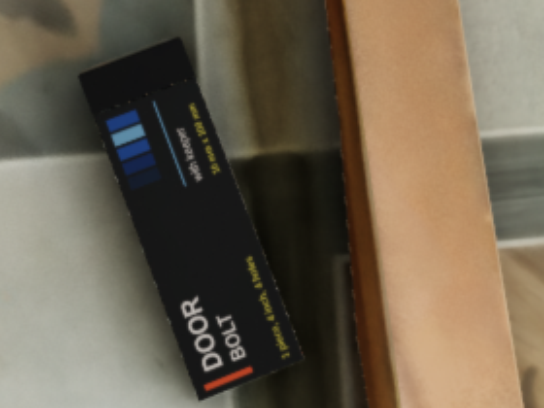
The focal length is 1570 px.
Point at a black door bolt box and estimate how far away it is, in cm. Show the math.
Pixel: (193, 241)
Edge pixels: (126, 53), (252, 381)
Size in pixels = sqrt((252 - 126)^2 + (381 - 53)^2) = 351 px
Physical size: about 15.4 cm
Depth = focal length * physical size / size in pixels = 1570 * 15.4 / 351 = 68.9 cm
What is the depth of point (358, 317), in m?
0.679
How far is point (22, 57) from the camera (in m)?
0.716
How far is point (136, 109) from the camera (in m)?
0.694
